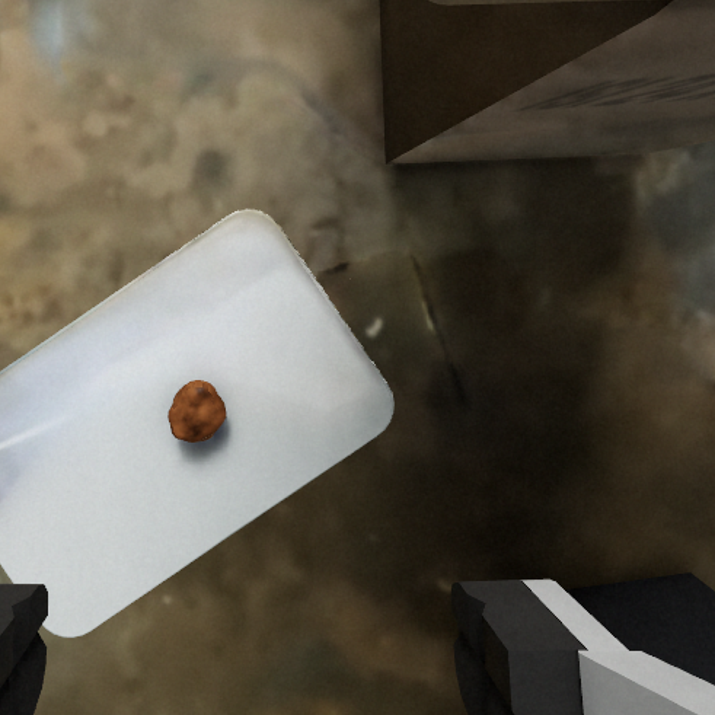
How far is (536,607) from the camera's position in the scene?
3.27 inches

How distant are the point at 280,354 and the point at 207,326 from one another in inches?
1.42

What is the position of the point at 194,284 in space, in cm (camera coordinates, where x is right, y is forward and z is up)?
(-8.0, 20.2, 3.7)

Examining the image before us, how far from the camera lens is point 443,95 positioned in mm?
180

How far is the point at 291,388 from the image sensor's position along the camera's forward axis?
0.226 m

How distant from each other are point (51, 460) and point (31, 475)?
1.2cm

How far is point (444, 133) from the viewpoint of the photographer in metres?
0.188

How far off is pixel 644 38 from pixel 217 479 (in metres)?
0.218

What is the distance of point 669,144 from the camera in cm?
27.0

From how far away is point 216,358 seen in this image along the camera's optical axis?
21.4 cm

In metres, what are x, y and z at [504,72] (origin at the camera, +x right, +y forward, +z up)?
(0.041, 0.139, 0.090)

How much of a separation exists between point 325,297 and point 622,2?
0.487ft

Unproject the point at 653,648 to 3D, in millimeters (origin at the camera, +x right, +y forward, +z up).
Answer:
(130, 324, -127)

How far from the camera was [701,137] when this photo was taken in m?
0.253

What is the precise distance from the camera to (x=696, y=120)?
0.205m

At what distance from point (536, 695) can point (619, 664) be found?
10 mm

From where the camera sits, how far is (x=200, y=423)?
0.204m
